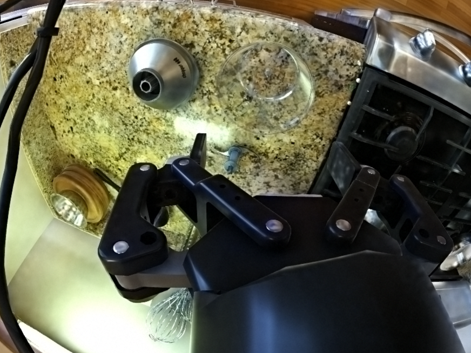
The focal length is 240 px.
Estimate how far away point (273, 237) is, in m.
0.07
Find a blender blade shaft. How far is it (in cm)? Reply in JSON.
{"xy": [231, 163], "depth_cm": 45.6}
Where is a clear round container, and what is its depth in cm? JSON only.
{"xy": [262, 80], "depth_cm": 40.7}
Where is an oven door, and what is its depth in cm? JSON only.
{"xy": [395, 14], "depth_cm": 34.8}
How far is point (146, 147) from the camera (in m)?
0.54
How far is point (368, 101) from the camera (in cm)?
38.2
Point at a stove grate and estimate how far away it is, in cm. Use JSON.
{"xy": [343, 136], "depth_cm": 42.9}
